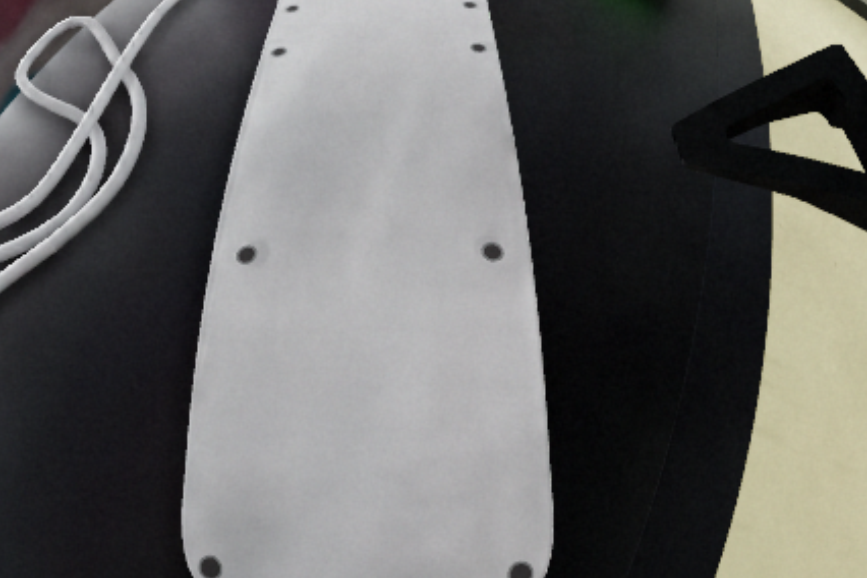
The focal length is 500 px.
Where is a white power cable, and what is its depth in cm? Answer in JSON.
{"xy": [47, 239], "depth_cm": 16.2}
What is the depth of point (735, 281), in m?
0.165
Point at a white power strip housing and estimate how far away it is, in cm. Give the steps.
Position in the image: (389, 277)
Edges: (199, 328), (536, 305)
Size in pixels = √((536 - 199)² + (328 - 305)²) = 338 px
True size ≈ 9.1 cm
Depth = focal length · true size / size in pixels = 500 · 9.1 / 338 = 13.5 cm
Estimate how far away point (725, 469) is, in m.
0.142
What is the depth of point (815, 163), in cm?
9.3
